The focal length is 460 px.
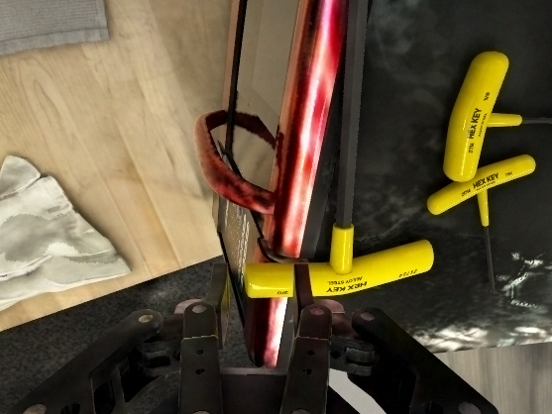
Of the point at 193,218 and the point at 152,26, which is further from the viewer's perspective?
the point at 193,218

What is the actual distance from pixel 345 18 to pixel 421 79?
0.210 ft

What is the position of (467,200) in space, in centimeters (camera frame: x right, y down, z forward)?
(13.6, -0.5, 32.8)

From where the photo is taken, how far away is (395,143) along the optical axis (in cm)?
29.2

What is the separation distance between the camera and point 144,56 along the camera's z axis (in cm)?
50.3

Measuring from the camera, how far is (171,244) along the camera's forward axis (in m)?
0.62

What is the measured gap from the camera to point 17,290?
53.5 cm

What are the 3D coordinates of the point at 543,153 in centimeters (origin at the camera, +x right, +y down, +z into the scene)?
(18.9, -3.8, 32.5)

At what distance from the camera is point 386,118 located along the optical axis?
28.3 centimetres

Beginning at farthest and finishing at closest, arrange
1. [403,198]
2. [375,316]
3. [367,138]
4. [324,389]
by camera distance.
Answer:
[403,198] → [367,138] → [375,316] → [324,389]

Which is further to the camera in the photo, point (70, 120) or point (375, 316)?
point (70, 120)

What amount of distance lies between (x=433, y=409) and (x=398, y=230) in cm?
20.4

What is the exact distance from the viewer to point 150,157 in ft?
1.82

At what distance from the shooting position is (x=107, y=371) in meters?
0.15

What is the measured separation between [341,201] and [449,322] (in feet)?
0.56

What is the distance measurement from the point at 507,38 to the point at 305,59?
0.412 feet

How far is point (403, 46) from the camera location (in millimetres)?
264
